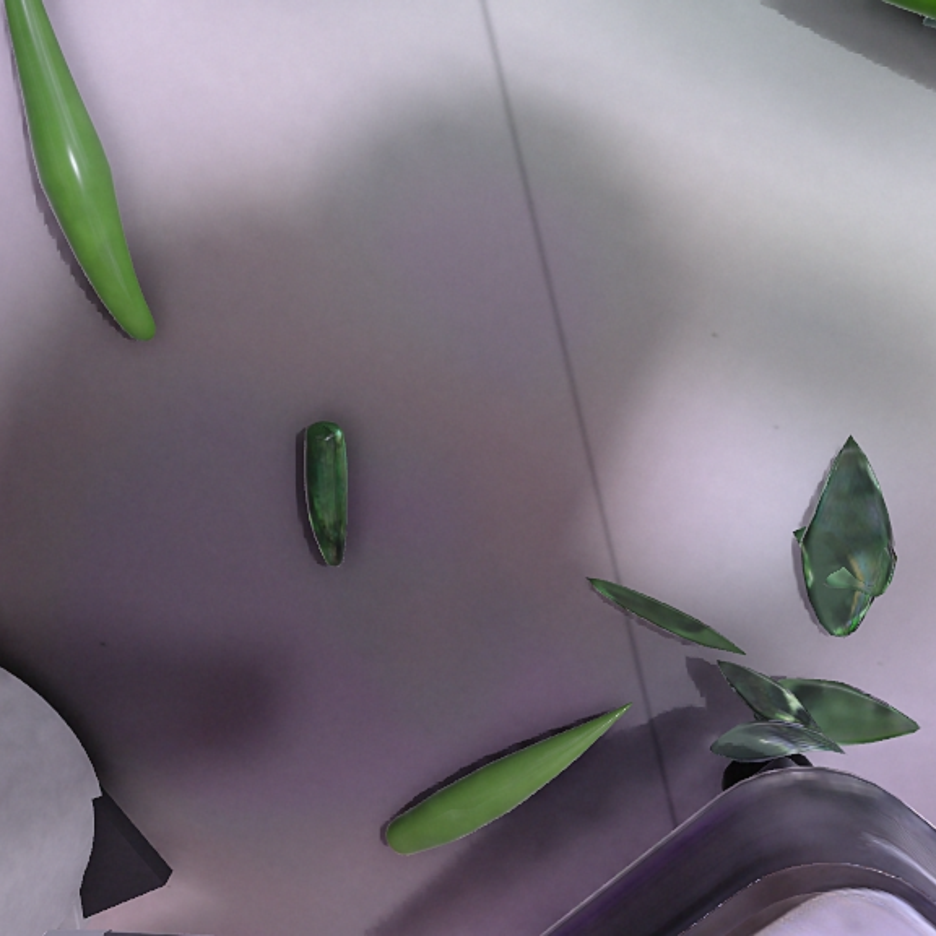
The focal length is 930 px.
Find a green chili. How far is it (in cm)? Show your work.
Pixel: (60, 169)
Endpoints: (39, 180), (108, 161)
Size in the image = sqrt((108 - 39)^2 + (180 - 161)^2) = 72 px
Physical size ≈ 2.1 cm
Depth = focal length * physical size / size in the image = 930 * 2.1 / 72 = 27.1 cm
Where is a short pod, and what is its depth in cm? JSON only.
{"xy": [330, 493], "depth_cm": 31.5}
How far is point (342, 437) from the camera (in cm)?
31.4
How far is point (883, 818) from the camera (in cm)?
27.1
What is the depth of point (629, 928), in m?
0.285
